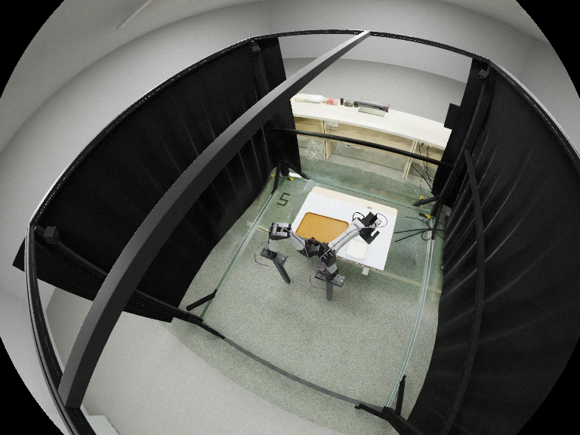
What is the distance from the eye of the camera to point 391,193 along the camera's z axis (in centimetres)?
259.0

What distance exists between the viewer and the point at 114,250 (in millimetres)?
1141

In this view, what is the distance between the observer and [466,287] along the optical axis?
117.9 cm

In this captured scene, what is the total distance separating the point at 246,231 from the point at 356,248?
148.8 centimetres

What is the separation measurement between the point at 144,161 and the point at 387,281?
2.376m

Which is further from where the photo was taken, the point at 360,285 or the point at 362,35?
the point at 360,285

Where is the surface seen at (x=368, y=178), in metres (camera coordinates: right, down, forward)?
(1.072, -0.533, 2.798)

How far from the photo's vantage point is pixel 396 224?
7.635 feet

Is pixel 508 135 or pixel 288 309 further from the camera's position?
pixel 288 309

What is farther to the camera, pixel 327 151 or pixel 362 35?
pixel 327 151

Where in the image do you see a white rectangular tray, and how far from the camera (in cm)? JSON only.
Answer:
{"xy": [360, 247], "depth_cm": 155.7}

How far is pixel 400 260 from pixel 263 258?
4.943 ft

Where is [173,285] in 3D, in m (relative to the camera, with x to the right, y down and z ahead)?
(-1.225, 0.710, 1.965)

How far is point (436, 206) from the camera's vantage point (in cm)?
213.8

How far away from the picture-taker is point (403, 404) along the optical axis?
1240 mm

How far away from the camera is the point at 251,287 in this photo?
7.215ft

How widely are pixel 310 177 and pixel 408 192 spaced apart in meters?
1.366

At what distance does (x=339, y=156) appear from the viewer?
10.219 feet
